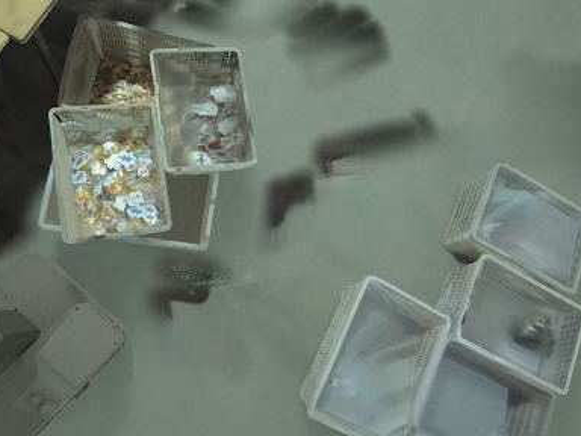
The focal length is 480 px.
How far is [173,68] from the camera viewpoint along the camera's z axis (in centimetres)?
191.6

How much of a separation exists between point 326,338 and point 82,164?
4.119 ft

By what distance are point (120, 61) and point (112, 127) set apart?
1.728ft

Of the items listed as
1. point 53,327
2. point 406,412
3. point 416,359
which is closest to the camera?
point 53,327

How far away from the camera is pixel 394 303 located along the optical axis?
7.106 ft

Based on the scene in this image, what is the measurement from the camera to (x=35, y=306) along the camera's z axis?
177.8 centimetres

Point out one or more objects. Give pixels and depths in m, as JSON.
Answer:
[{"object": "white basket", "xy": [61, 159], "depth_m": 1.691}]

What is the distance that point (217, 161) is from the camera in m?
1.924

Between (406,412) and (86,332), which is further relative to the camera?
(406,412)

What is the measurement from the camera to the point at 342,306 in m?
2.170

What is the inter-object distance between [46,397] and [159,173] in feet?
2.616

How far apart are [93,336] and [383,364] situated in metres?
1.142

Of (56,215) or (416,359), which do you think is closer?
(56,215)

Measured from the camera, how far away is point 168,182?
2.131m

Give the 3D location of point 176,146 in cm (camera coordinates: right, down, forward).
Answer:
(-44.7, -28.2, 188.9)

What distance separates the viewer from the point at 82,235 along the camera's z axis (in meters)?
1.749

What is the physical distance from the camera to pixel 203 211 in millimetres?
2145

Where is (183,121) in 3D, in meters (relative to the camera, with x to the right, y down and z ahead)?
(-0.423, -0.382, 1.913)
